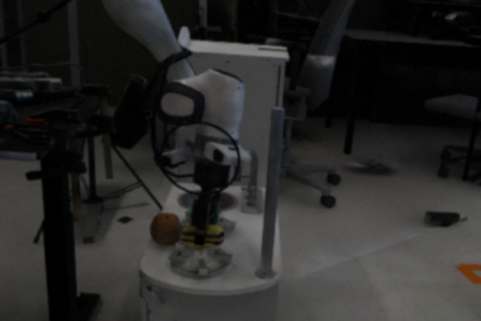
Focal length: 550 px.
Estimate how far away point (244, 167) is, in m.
1.623
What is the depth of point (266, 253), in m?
1.137
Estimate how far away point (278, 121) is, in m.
1.038
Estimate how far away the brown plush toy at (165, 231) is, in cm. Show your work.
Physical size ~ 7.4 cm
Endpoints: (165, 213), (165, 245)
Apparent size = 245 - 213 = 32 px
Distance from the camera = focal length * physical size / apparent size = 550 * 7.4 / 32 = 127.2 cm
